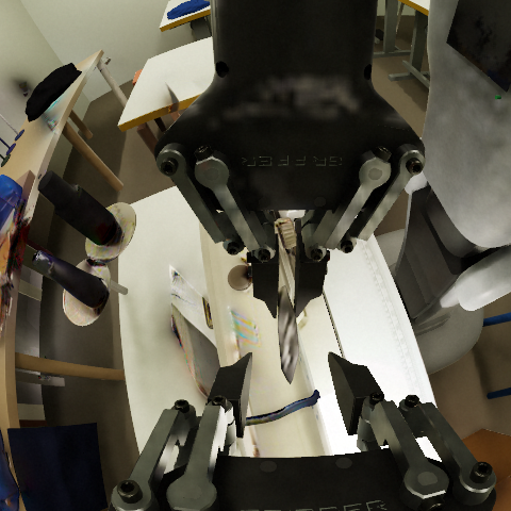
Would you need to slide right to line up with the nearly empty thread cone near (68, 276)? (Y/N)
N
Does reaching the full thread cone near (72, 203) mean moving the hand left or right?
For the full thread cone near (72, 203), it's left.
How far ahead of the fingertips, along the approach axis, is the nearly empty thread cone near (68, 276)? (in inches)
I'd say 5.4 inches.
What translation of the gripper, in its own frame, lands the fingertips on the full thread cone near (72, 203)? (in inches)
It's 11.2 inches to the left, 4.5 inches up and 6.4 inches forward.
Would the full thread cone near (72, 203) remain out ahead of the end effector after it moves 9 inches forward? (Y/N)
N
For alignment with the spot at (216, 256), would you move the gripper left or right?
For the spot at (216, 256), it's left.
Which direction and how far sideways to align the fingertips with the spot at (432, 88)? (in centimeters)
About 14.9 centimeters to the right.
